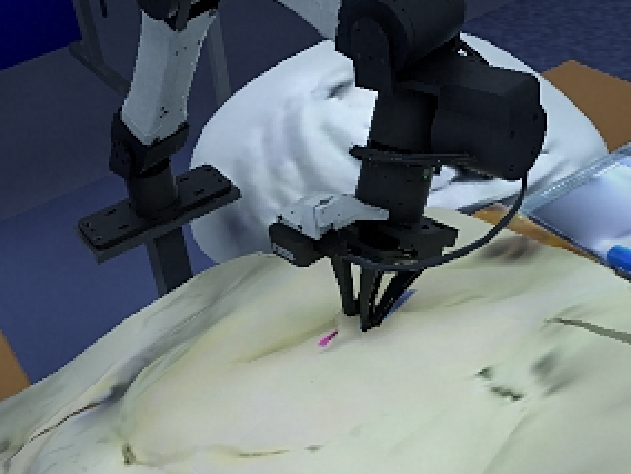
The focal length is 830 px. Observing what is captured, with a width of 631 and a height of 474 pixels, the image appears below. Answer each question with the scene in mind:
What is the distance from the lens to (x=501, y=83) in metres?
0.588

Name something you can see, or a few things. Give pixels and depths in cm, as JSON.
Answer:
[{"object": "cream garment", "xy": [265, 432], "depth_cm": 61.9}]

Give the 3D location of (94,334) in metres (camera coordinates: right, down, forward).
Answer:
(-0.546, 0.241, 1.983)

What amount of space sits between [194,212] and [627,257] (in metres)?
0.502

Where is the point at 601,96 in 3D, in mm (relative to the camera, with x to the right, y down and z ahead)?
(560, -275, 1753)

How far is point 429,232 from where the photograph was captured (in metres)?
0.647

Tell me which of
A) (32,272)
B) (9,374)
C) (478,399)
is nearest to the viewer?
(478,399)

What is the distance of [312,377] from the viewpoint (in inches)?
25.83

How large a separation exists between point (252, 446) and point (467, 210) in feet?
1.994

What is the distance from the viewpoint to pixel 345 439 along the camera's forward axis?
61.6cm

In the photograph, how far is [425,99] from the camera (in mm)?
634

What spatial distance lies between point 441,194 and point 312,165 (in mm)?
180

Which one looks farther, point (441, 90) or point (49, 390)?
point (49, 390)

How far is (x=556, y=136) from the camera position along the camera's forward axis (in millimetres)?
1175

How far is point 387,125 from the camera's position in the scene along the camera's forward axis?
2.115 feet

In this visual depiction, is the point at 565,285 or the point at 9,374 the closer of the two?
the point at 565,285

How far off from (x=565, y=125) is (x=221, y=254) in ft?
1.646

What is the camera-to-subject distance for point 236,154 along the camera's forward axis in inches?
47.47
